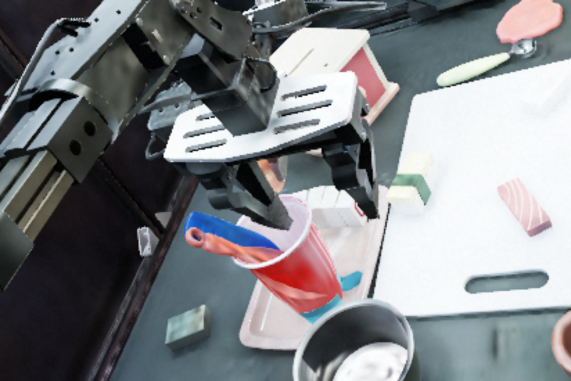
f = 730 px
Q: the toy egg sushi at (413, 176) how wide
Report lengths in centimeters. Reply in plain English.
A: Roughly 4cm.
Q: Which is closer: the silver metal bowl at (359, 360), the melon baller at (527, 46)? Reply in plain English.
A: The silver metal bowl is closer to the camera.
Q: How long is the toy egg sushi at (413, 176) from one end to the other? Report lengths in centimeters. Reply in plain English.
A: close to 8cm
